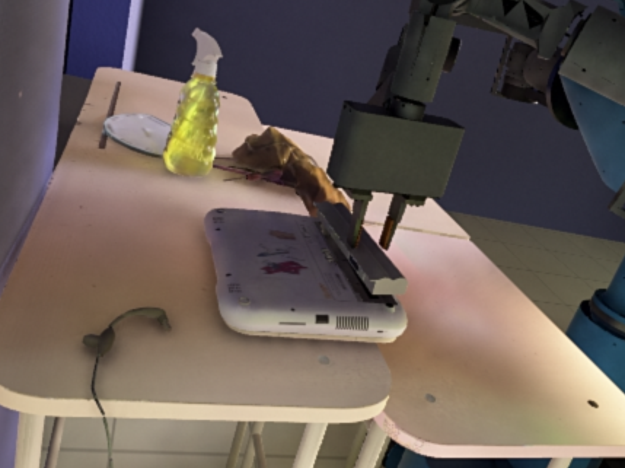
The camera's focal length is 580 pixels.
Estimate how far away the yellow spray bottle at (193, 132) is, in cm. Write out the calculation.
Physical span ≈ 16.0 cm
Edge pixels: (183, 176), (208, 76)
Span in pixels = √((208 − 183)² + (176 − 76)²) = 103 px
Depth = focal length × physical span / span in pixels = 580 × 16.0 / 103 = 90.1 cm
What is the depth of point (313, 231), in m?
0.781
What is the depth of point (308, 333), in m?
0.601
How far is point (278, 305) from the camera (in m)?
0.593
